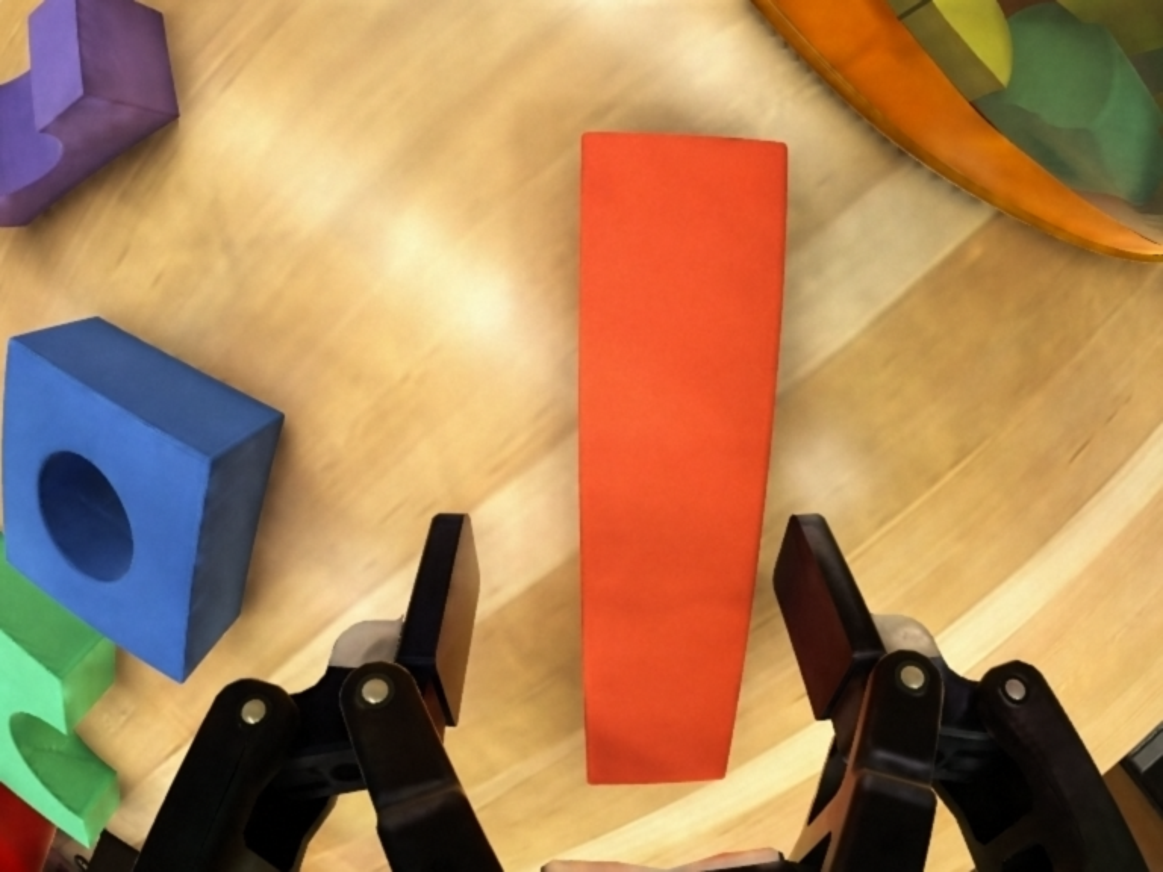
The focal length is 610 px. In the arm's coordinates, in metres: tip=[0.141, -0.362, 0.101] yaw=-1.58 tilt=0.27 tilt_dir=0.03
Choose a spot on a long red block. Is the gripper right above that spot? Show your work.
Long red block: at (644, 232)
Going straight down, the gripper lands at: (623, 478)
Gap right in the image ≈ 0.000 m
Gap up in the image ≈ 0.060 m
Image right, in the arm's axes = (cos(yaw), sin(yaw)) = (cos(-1.58), sin(-1.58)) = (-0.009, -1.000)
Image up, in the arm's axes = (-sin(yaw), cos(yaw)) = (1.000, -0.009)
Move = gap right × image right + gap up × image up = 0.000 × (-0.009, -1.000) + 0.060 × (1.000, -0.009) = (0.060, -0.001) m
Goal = tip + move = (0.141, -0.362) + (0.060, -0.001) = (0.201, -0.363) m
Length of the move = √(0.060² + (-0.001)²) = 0.060 m
Lined up (within 0.02 m)? 0.060 ≥ 0.02, so no
